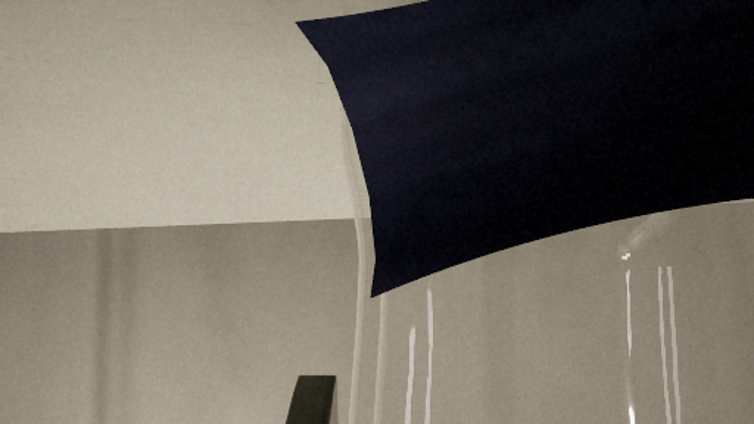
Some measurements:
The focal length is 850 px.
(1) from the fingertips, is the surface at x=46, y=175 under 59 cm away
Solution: yep
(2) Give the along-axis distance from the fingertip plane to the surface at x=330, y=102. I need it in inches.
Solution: 2.1 in ahead.
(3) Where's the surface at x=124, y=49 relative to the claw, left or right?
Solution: Left!
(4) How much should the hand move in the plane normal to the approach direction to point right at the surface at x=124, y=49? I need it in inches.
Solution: It's 3.4 in to the left and 2.6 in up in the gripper's frame.
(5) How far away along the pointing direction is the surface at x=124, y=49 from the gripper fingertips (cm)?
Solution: About 1.1 cm along the axis.
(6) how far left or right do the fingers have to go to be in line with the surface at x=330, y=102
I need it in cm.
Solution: Just about 4.9 cm to the left.
